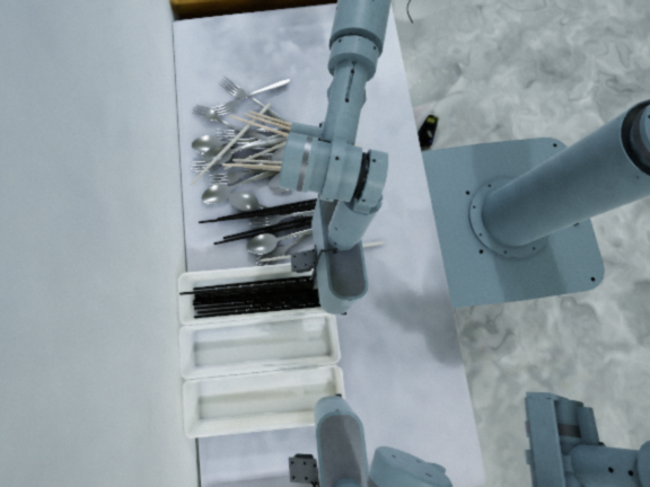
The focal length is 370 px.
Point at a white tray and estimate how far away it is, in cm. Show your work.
Position in the image: (221, 355)
Opposite edges: (179, 353), (338, 336)
Size in pixels = √((338 - 179)² + (353 - 336)²) = 160 px
Actual size ≈ 27.7 cm
Depth = focal length · actual size / size in pixels = 370 · 27.7 / 160 = 64.1 cm
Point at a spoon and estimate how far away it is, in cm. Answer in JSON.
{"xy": [217, 196], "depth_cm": 75.2}
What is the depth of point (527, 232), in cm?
100.3
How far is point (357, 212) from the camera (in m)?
0.369
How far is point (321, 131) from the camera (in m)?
0.347
